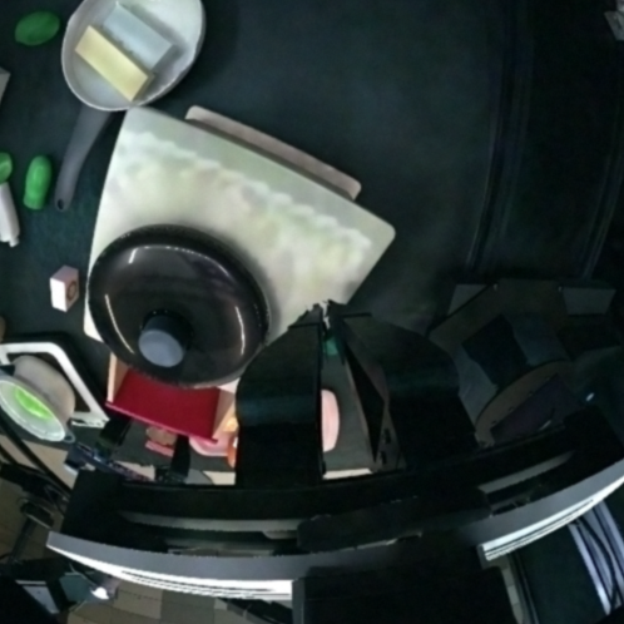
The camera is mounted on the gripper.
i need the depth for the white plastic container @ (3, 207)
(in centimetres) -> 19.2
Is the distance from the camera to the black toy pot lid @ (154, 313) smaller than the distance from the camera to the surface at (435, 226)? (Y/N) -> Y
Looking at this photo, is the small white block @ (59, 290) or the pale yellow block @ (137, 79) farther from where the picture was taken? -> small white block
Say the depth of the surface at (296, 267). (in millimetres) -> 165
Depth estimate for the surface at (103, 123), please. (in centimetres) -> 17.0
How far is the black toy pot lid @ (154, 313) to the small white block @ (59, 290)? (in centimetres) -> 19.3
